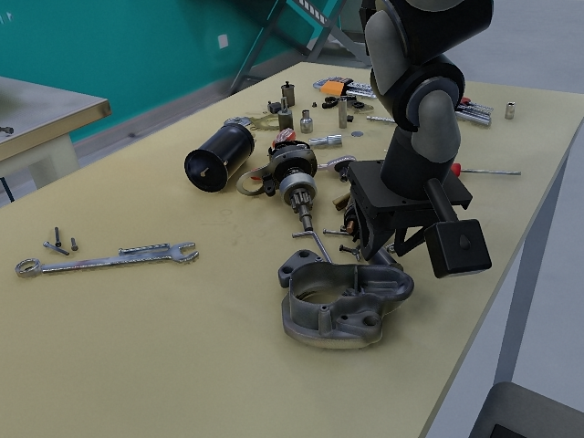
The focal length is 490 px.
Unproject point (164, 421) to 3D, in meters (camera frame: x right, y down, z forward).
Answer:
(-0.102, 0.163, 0.395)

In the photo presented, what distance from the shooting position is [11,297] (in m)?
0.541

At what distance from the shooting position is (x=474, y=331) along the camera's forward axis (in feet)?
1.493

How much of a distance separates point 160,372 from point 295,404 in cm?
12.7

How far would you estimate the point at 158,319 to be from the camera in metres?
0.494

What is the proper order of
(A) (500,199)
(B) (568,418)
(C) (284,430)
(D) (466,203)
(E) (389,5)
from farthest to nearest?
(B) (568,418) > (A) (500,199) > (D) (466,203) > (C) (284,430) > (E) (389,5)

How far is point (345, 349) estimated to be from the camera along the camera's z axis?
1.455ft

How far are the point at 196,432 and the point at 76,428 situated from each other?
100 mm

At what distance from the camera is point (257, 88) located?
1087 millimetres

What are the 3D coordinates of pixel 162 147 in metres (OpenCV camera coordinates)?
(-0.225, -0.125, 0.854)

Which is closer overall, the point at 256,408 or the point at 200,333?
the point at 256,408

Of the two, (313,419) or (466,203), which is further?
(466,203)

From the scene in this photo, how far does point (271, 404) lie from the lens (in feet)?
1.314

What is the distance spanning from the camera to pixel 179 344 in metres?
0.464

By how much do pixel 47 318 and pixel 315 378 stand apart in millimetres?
289

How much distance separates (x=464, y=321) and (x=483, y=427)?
617 mm

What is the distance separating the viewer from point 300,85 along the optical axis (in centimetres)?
107.9

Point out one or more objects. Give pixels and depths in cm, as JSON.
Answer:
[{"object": "black motor housing", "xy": [221, 148], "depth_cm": 68.8}, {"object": "grey cast drive housing", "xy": [387, 292], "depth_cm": 47.6}, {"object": "silver combination wrench", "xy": [57, 267], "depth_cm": 57.2}]
